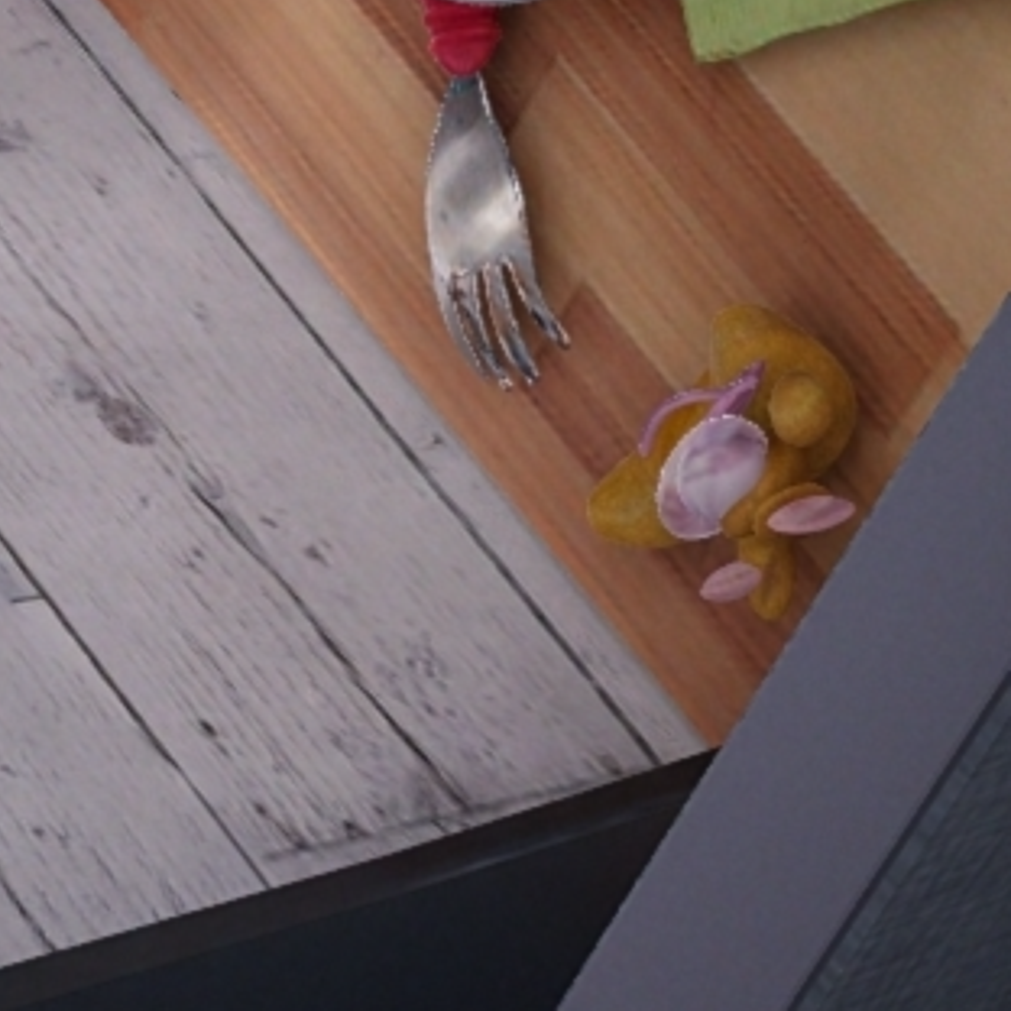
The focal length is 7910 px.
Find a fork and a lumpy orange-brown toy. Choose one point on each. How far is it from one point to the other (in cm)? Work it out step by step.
Fork: at (464, 134), depth ~ 149.7 cm
Lumpy orange-brown toy: at (759, 367), depth ~ 141.8 cm
Difference across the image ~ 6.4 cm
Depth difference = 149.7 - 141.8 = 7.9 cm
Distance = sqrt(difference across the image**2 + depth difference**2) = sqrt(6.4**2 + 7.9**2) = 10.2 cm
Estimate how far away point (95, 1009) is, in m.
1.326
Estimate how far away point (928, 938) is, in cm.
115.0
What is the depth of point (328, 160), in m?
1.544
